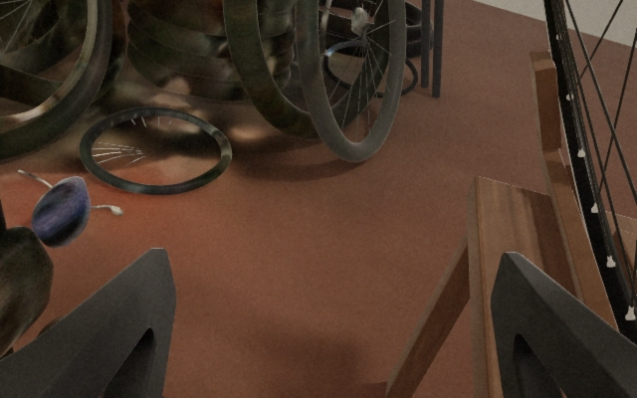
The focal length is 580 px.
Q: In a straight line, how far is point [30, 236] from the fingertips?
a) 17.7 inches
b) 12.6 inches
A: b
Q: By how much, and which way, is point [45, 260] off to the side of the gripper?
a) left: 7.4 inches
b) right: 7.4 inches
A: a
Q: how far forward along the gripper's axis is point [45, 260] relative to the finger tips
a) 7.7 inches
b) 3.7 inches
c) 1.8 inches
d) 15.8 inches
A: a
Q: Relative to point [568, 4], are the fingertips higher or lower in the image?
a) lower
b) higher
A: a
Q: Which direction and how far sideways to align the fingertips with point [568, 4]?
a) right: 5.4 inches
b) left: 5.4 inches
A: a
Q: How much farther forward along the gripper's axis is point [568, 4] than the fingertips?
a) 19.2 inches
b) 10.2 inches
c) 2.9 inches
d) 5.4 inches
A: b
